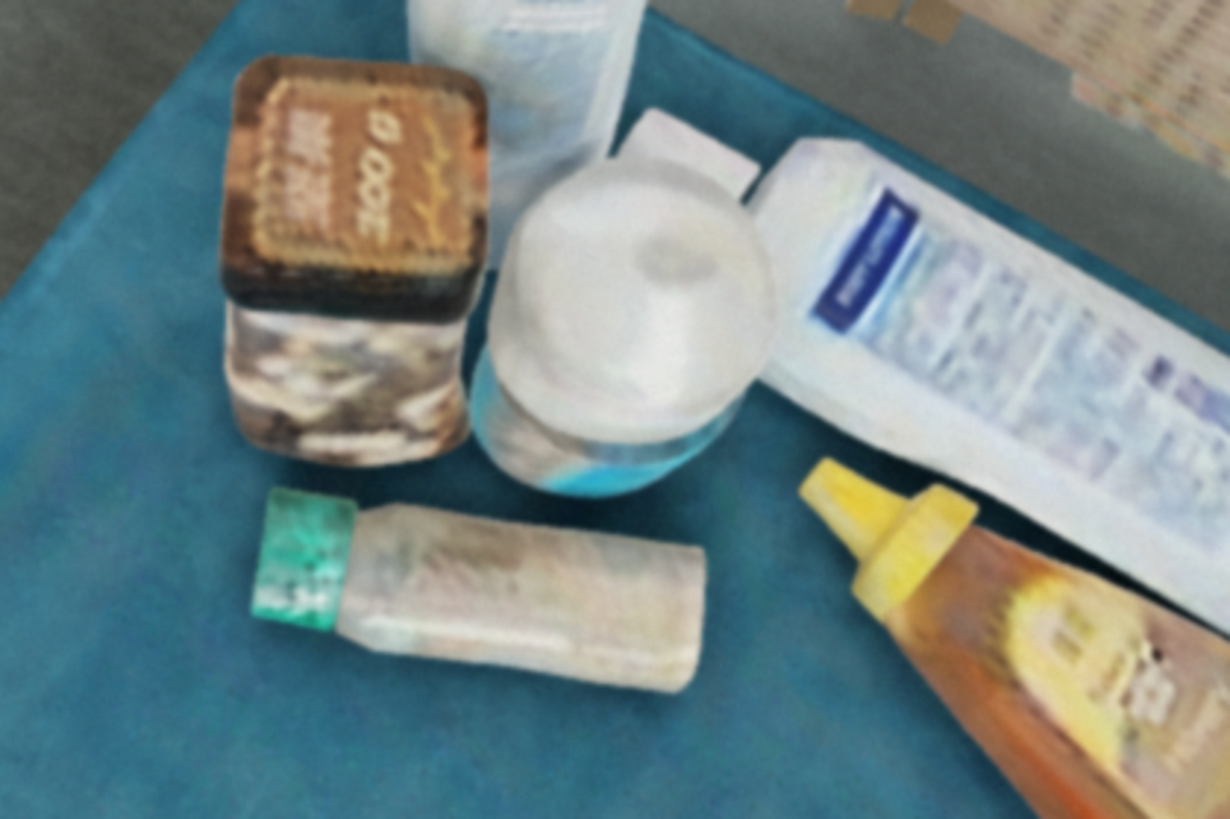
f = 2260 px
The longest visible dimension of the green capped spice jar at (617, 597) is four inches.
